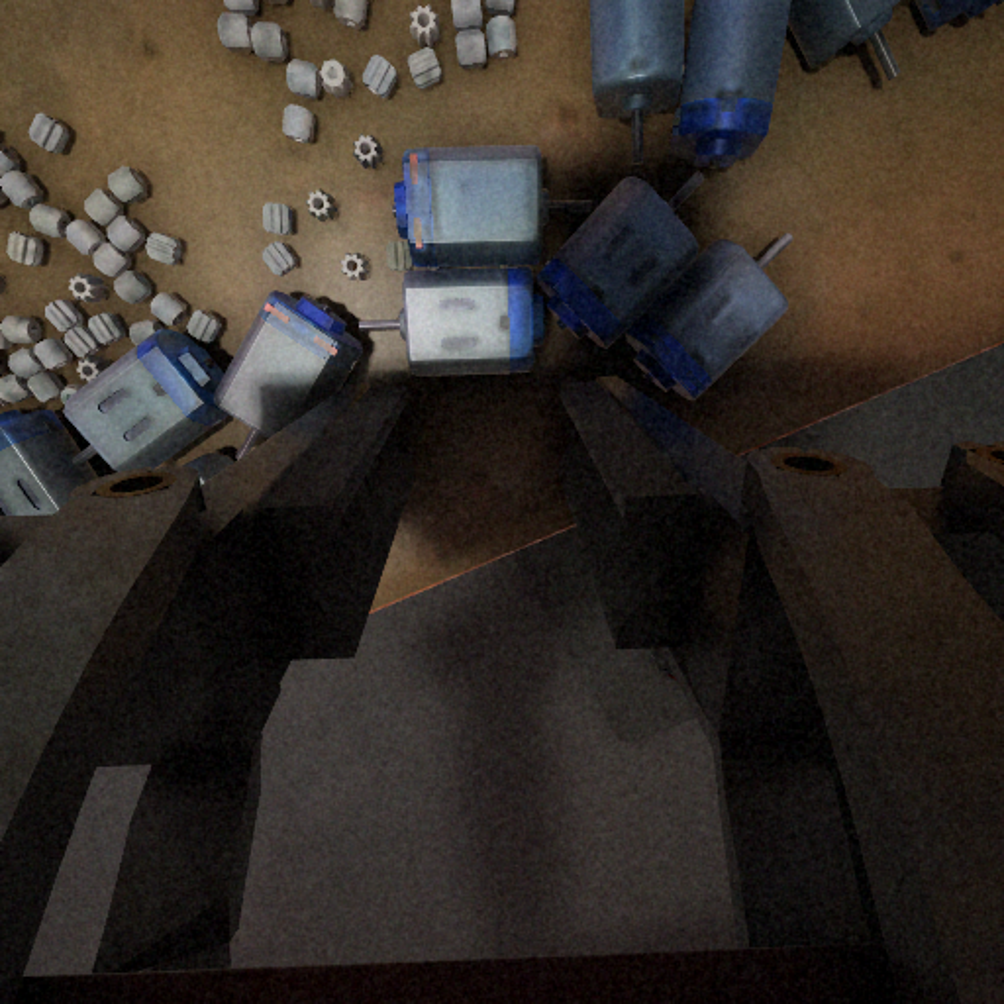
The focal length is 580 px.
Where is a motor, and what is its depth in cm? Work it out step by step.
Position in the image: (438, 332)
Endpoints: (359, 324), (546, 319)
Size in the image = √((546 − 359)² + (324 − 319)²) = 187 px
Physical size ≈ 3.6 cm
Distance = focal length × physical size ÷ size in the image = 580 × 3.6 ÷ 187 = 11.2 cm
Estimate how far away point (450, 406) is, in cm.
12.6
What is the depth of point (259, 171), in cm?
11.2
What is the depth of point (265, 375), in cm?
10.9
